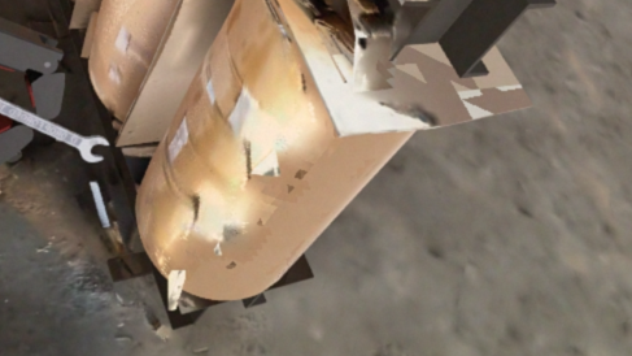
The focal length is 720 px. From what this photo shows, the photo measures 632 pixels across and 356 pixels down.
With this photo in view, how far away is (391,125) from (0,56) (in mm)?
396

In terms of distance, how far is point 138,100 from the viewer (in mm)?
955

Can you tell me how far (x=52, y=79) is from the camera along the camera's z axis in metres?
0.751

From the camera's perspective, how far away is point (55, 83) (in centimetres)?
75.4

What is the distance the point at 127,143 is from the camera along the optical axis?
1.053 metres

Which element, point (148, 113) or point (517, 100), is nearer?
point (517, 100)

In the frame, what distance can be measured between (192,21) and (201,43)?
0.052m

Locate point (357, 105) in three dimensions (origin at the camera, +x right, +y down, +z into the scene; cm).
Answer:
(3.6, -6.2, 62.5)

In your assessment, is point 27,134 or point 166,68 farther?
point 166,68

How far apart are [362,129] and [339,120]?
0.022m

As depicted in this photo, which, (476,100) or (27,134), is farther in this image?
(27,134)

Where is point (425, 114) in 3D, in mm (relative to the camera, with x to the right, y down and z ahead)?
(98, -57, 658)

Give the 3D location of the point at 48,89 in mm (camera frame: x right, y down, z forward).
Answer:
(-283, -94, 754)

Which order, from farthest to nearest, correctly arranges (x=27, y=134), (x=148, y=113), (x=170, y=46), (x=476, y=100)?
1. (x=148, y=113)
2. (x=170, y=46)
3. (x=27, y=134)
4. (x=476, y=100)

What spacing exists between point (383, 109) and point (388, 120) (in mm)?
11

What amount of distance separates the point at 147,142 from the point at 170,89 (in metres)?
0.144

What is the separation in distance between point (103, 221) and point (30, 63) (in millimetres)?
437

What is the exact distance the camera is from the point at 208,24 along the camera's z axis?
0.861 meters

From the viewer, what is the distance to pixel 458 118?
67.5cm

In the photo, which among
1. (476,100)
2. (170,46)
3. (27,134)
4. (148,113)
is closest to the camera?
(476,100)

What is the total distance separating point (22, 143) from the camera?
773 mm

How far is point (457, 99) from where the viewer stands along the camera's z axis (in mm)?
689

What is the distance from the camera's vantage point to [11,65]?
2.363 feet
